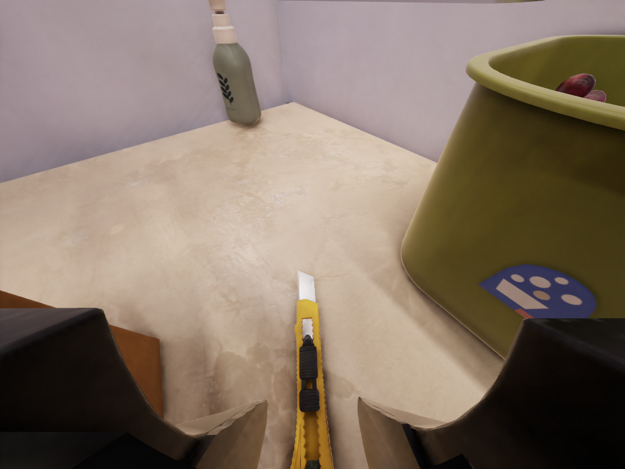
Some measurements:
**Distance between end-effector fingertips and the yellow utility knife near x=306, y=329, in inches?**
That's about 3 inches.

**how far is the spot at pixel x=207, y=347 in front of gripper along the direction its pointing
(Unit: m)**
Approximately 0.06 metres.

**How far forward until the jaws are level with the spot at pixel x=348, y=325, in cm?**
About 7 centimetres along the axis.

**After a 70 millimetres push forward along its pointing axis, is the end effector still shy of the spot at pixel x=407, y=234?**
yes

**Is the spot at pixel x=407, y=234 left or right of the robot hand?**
Right, I think.

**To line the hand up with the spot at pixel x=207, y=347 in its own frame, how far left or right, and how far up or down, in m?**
It's 0.09 metres to the left and 0.02 metres down.

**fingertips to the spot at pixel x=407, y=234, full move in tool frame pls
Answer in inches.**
Measured from the fingertips in the gripper's own frame, the spot at pixel x=407, y=234 lies 4 inches to the right, 3 inches up and 4 inches forward.

